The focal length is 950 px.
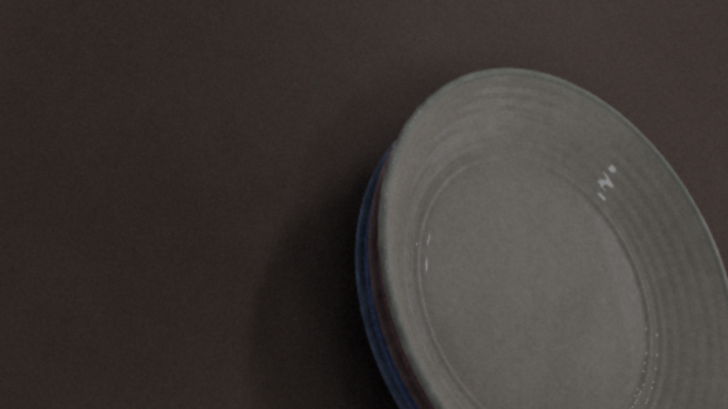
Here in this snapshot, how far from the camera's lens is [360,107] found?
44.6 centimetres

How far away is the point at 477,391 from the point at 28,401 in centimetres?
16.7

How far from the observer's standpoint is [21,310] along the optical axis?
333 millimetres

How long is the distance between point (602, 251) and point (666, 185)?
50mm

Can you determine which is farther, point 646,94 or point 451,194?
point 646,94

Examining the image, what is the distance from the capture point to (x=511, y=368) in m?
0.393

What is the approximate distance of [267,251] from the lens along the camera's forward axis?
1.278 ft

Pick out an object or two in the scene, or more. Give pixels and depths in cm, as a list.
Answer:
- beige plate [543,196]: 44.2 cm

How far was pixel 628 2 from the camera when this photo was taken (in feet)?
1.946

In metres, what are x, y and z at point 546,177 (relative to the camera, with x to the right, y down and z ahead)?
(0.087, -0.013, 0.449)

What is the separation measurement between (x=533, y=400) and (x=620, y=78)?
0.239 m

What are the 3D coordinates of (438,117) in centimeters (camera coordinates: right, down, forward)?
(3.2, -3.7, 40.4)

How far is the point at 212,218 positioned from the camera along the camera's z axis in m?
0.384

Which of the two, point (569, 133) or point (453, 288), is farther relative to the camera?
point (569, 133)

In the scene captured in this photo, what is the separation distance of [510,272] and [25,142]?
20.3cm

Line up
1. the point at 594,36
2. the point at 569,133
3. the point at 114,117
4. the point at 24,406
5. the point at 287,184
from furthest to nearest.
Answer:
the point at 594,36 > the point at 569,133 > the point at 287,184 > the point at 114,117 > the point at 24,406

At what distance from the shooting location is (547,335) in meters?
0.410

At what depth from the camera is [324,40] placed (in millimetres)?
453
